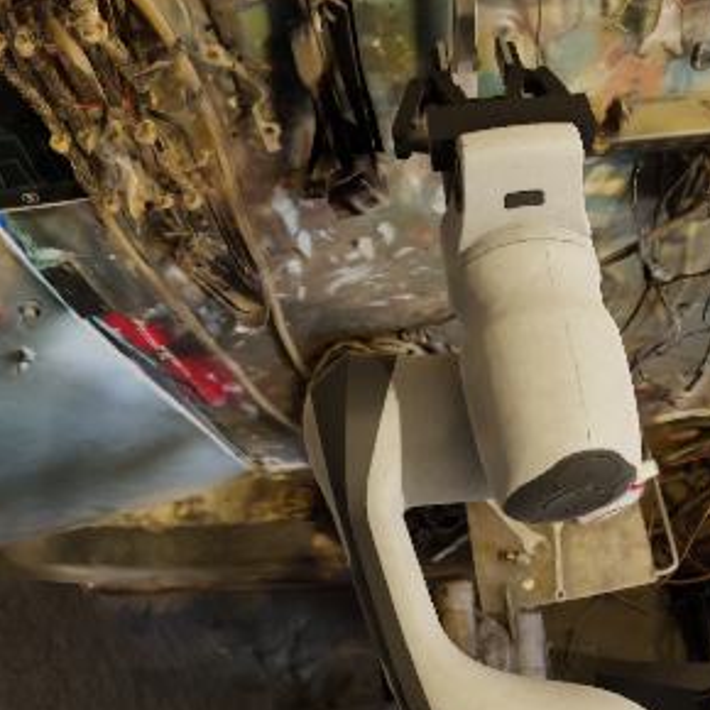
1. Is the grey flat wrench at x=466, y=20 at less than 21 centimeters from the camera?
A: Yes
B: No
B
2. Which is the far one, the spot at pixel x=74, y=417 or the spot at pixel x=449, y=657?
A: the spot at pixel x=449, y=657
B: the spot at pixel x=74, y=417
B
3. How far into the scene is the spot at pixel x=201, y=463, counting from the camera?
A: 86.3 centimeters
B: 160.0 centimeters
B
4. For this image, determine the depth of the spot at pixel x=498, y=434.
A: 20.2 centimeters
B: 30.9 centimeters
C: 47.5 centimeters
B
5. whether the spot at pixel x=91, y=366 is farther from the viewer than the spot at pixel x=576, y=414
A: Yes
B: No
A
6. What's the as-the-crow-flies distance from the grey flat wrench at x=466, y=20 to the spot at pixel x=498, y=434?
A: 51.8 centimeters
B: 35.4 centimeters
B
